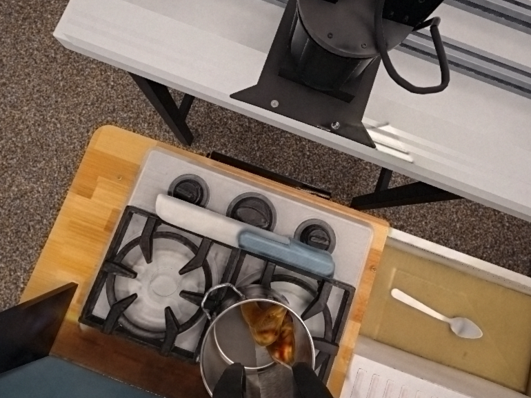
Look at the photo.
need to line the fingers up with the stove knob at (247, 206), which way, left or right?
left
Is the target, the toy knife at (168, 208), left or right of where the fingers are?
left
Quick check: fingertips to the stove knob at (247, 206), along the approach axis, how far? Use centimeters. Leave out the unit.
10.2
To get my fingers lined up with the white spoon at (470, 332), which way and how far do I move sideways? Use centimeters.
31.6 to the right
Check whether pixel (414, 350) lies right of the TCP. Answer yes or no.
Yes.
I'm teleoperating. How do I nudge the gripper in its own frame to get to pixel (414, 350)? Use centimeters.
24.4 to the right / 9.0 down / 24.4 forward
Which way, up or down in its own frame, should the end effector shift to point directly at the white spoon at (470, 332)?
down
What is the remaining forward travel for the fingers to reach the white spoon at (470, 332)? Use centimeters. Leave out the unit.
22.3
